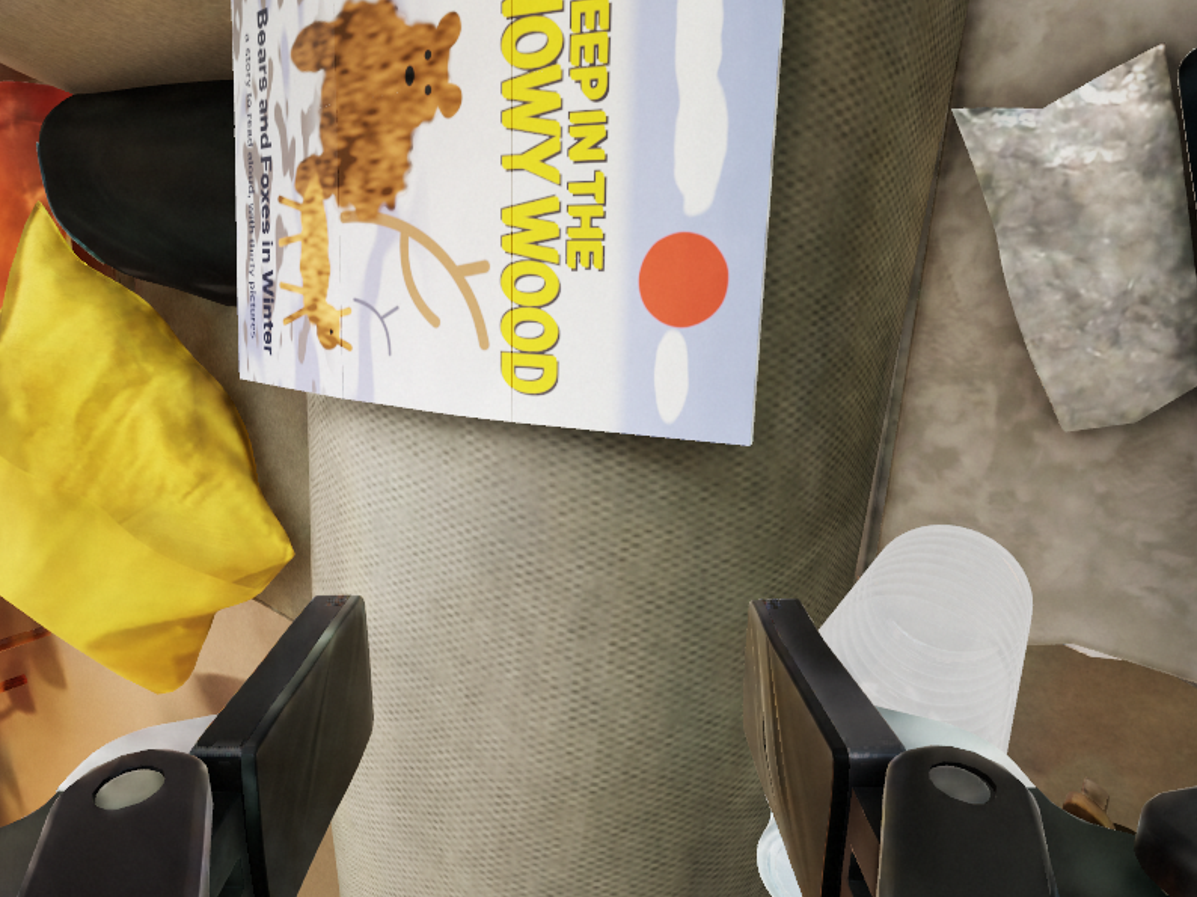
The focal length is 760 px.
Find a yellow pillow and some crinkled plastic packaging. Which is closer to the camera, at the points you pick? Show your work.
Yellow pillow: pixel (107, 511), depth ≈ 73.9 cm
Crinkled plastic packaging: pixel (1046, 192), depth ≈ 26.1 cm
Comparison: 26.1 < 73.9
Closer: crinkled plastic packaging
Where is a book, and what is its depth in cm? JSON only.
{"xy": [516, 208], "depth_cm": 22.9}
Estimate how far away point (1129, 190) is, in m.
0.258
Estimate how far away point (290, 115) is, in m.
0.281
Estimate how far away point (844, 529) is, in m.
0.313
